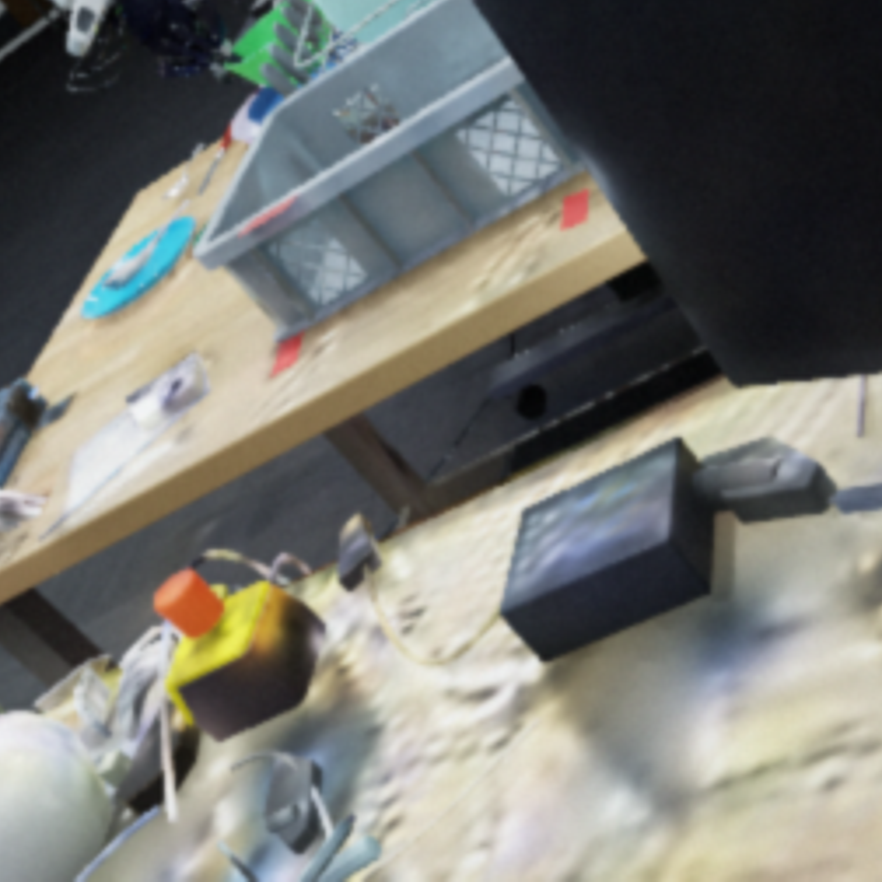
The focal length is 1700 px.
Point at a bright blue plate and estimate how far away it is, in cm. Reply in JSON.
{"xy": [96, 306], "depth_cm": 205.8}
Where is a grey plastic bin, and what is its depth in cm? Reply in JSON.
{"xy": [446, 197], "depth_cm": 143.7}
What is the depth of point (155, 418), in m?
1.594
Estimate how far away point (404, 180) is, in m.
1.450
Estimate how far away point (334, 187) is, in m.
1.443
